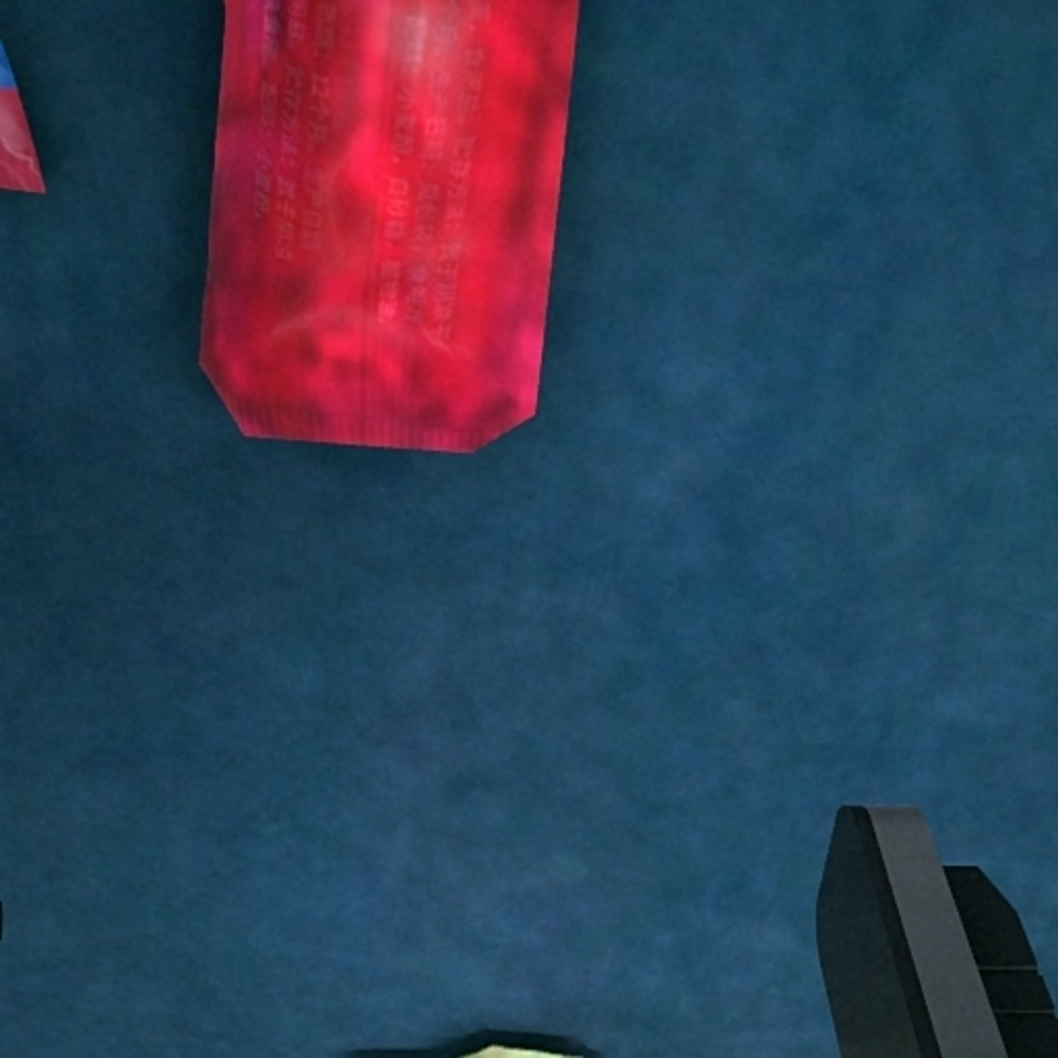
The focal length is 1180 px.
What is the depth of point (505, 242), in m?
0.179
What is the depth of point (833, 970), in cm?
11.6
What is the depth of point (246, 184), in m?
0.174
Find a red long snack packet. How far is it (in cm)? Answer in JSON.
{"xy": [319, 158], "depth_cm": 16.4}
